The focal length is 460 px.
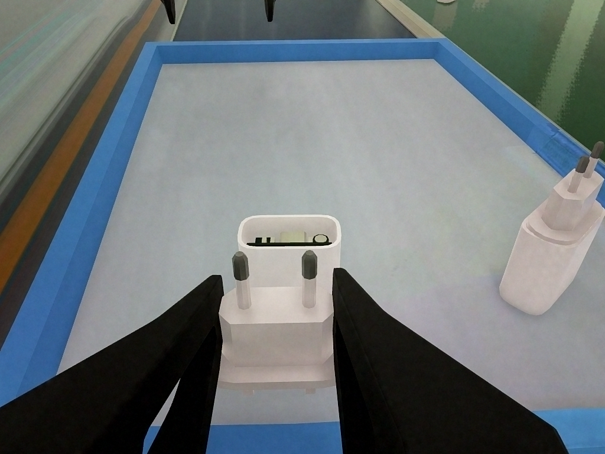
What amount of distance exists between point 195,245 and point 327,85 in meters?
0.277

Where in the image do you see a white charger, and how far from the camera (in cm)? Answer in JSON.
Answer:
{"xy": [532, 285], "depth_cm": 22.6}

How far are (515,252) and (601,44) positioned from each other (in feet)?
1.904

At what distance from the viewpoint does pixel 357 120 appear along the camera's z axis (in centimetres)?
42.0

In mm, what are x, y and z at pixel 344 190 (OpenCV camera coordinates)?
(30, -26, 329)

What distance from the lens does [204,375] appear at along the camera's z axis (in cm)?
11.3

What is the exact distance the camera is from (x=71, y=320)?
23.6 cm

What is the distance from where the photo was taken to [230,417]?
0.194 m

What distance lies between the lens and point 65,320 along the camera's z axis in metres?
0.231

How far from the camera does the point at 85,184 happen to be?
0.307 meters

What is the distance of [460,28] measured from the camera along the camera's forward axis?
0.702 metres

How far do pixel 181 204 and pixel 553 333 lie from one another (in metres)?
0.237

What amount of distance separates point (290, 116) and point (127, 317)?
0.840ft

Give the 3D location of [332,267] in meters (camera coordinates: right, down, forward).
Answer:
(0.014, 0.019, 0.218)

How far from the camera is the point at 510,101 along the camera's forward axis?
0.408m

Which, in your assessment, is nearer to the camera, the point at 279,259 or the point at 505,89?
the point at 279,259

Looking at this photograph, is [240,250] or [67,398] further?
[240,250]
